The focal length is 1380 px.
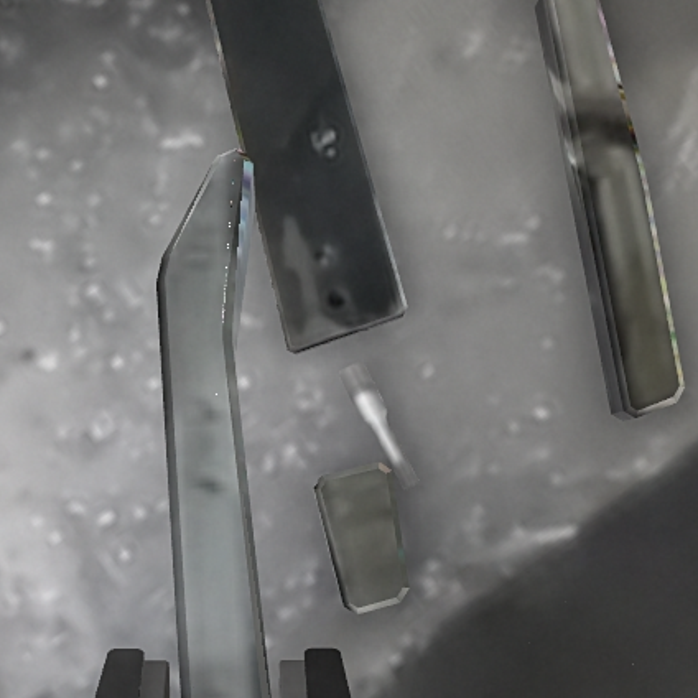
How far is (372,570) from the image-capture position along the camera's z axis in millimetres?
287

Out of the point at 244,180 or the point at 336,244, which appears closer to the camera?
the point at 244,180

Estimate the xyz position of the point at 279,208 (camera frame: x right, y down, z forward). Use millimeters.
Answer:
(-15, -31, 299)

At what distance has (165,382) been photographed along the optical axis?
0.620ft

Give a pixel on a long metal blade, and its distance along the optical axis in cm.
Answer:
(236, 690), 17.0 cm

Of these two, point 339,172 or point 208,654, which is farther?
point 339,172

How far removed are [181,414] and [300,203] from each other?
0.12m

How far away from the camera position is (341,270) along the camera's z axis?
11.74 inches

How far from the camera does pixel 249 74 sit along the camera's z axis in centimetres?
30.1

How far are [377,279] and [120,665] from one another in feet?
0.49

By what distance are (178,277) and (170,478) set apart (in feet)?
0.10

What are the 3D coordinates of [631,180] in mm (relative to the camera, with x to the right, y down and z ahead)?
(59, -36, 296)

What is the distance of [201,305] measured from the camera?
0.19 meters

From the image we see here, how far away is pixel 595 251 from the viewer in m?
0.30

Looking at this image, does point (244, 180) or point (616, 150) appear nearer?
point (244, 180)

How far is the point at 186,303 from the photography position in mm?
194

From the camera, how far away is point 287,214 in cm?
29.9
